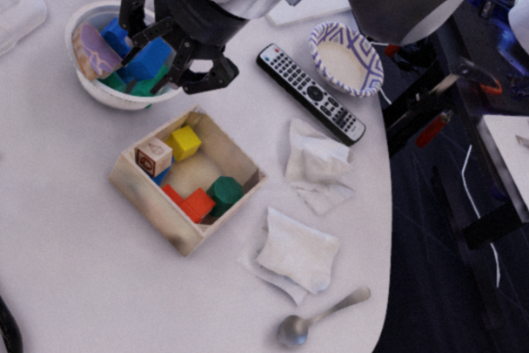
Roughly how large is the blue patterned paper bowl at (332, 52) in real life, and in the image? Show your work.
Actual size ≈ 14.9 cm
Edges: (311, 32), (380, 88)
Apparent size = √((380 − 311)² + (88 − 32)²) = 89 px
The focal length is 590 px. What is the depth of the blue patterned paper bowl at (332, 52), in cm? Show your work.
Distance = focal length × actual size / apparent size = 590 × 14.9 / 89 = 98.8 cm
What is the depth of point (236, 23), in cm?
53.3
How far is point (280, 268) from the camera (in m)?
0.75
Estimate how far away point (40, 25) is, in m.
0.75
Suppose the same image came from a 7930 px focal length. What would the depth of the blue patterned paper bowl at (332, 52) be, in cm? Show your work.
Distance = focal length × actual size / apparent size = 7930 × 14.9 / 89 = 1327.6 cm
